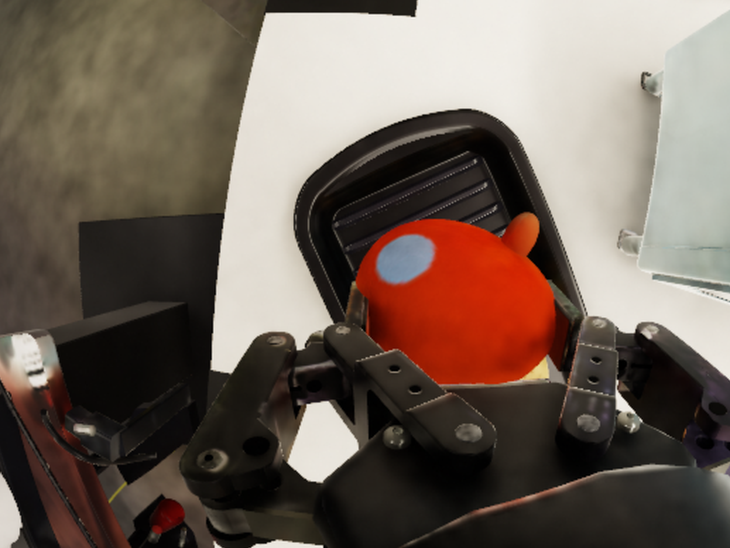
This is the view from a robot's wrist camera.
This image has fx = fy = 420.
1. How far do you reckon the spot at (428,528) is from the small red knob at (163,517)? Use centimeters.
58.2 centimeters
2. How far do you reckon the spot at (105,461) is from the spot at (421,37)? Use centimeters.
39.5 centimeters
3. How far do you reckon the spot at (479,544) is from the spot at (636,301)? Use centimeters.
30.4 centimeters
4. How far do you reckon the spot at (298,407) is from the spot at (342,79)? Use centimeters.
23.2 centimeters
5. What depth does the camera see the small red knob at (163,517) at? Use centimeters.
46.6 centimeters
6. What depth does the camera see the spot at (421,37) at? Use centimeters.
26.5 centimeters
